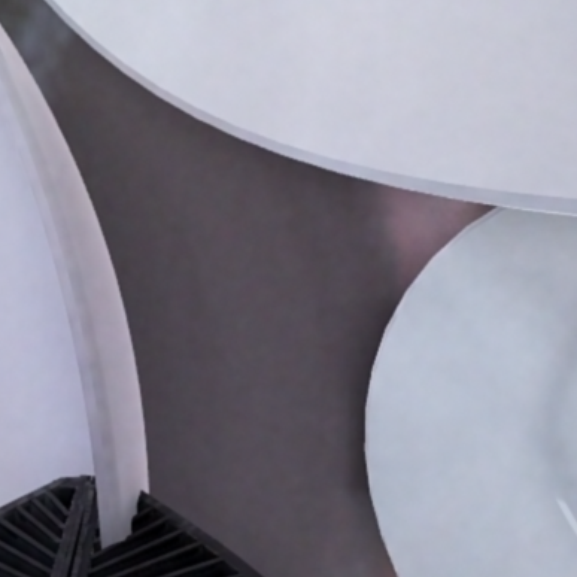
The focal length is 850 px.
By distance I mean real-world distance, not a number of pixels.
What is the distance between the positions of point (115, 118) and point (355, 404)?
0.070 meters

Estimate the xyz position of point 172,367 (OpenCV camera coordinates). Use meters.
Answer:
(-0.022, 0.015, 0.162)

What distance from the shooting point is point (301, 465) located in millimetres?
148

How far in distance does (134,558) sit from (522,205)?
0.199 feet

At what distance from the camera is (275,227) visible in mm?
143

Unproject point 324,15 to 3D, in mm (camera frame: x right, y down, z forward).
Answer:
(5, -37, 113)

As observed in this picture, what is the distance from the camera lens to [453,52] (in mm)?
103

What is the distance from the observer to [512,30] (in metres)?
0.102

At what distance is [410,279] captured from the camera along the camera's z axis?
0.131 metres

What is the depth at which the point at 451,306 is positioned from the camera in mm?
108

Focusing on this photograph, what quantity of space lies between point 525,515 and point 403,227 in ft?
0.139

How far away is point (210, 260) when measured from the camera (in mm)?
152

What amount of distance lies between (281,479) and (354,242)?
4.5cm

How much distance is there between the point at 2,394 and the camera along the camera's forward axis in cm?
16.8

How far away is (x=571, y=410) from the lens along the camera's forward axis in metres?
0.117

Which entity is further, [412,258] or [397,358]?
[412,258]

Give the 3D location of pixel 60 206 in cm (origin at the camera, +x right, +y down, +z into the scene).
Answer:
(-2.9, -1.0, 10.5)

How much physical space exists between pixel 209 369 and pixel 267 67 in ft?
0.215
